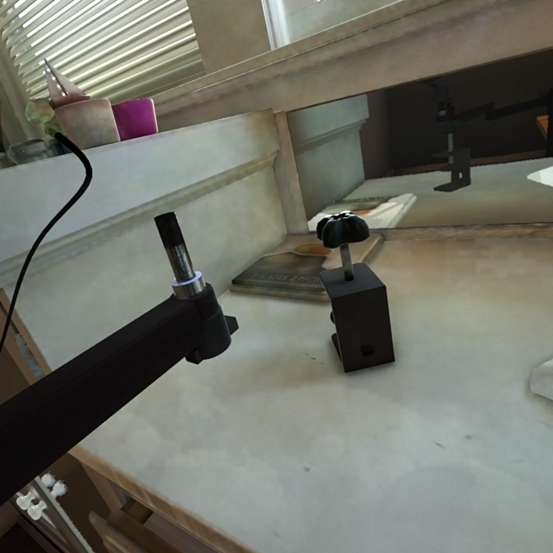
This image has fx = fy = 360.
The surface at x=8, y=134 is more remote from the camera than the surface at x=256, y=107 by 41cm.
Checking the surface at x=361, y=313 against the flat rectangular slab at x=252, y=291, the farther from the camera turns out to be the flat rectangular slab at x=252, y=291.
A string stretched from the black clamp at x=358, y=344 to the flat rectangular slab at x=252, y=291 would measure 21cm.
Between the surface at x=274, y=479 and the black clamp at x=358, y=344, the more distant from the lens is the black clamp at x=358, y=344.
The z-distance from the camera to the surface at x=215, y=269 is 49cm.
